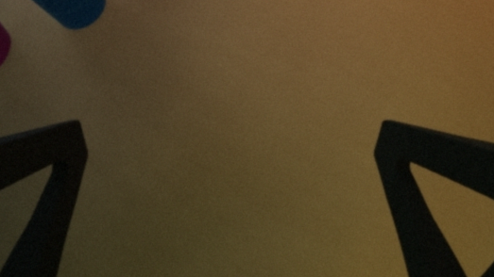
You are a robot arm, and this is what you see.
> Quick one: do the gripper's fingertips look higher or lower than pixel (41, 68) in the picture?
lower
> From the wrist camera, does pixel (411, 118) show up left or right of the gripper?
right
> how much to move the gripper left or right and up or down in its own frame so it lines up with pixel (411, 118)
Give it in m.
right 0.182 and down 0.075
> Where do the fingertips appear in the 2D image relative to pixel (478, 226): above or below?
above
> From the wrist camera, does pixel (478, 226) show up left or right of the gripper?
right
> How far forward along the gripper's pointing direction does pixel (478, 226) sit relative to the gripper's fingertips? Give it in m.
0.063
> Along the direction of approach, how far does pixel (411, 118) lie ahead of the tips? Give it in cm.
14.6
